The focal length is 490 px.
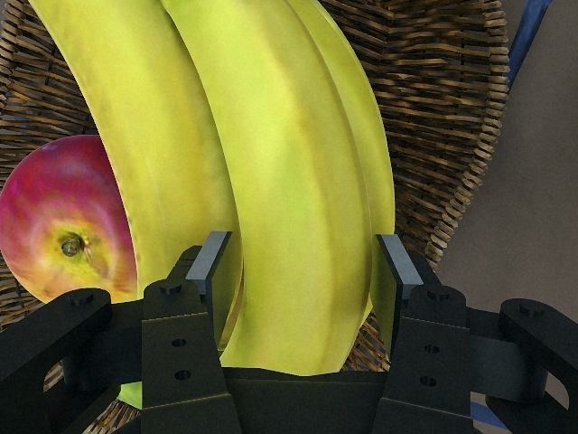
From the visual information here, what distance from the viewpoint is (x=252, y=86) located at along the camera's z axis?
128 mm

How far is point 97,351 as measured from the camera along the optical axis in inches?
4.16

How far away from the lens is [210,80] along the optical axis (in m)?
0.133

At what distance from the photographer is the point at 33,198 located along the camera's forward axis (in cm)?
17.6

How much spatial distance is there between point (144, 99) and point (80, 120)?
9.2 centimetres

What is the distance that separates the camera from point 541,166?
236mm

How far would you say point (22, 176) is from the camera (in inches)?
7.06

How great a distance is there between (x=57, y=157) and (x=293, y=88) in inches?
3.95

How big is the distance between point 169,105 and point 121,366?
0.259 feet

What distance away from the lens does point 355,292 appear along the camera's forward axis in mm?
138

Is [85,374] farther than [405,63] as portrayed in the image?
No

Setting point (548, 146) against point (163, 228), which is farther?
point (548, 146)

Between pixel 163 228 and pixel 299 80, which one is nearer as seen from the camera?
pixel 299 80

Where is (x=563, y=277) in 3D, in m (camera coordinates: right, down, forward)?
(0.138, 0.030, 0.249)

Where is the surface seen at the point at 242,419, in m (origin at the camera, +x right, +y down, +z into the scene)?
(-0.007, 0.031, 0.075)

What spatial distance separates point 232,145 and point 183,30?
0.119 ft

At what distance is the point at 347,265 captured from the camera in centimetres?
13.3
